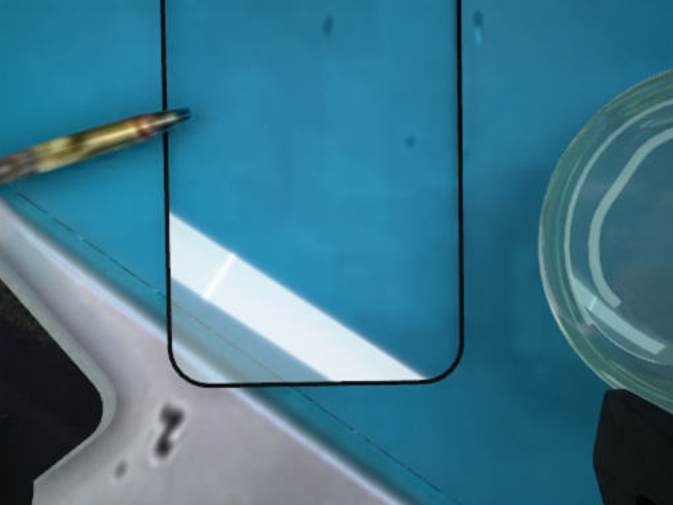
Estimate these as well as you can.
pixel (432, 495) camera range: 19.6 centimetres
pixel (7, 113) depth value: 19.0 centimetres
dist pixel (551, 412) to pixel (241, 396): 7.6 centimetres
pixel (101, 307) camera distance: 19.3 centimetres
